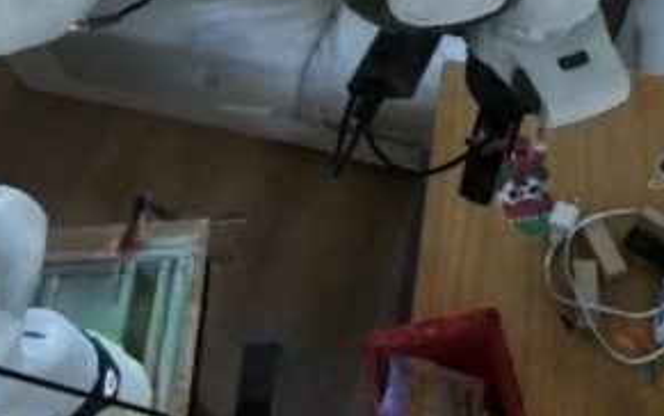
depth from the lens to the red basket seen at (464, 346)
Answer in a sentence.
It's 76.2 cm away.
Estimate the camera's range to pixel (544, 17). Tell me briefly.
43.4 cm or so.
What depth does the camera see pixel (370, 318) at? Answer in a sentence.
Its depth is about 179.3 cm.
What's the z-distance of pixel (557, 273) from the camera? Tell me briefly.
80.0 cm from the camera.
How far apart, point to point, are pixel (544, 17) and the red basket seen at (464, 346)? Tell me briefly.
Around 41.7 cm, point to point.
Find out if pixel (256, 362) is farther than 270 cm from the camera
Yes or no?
No.
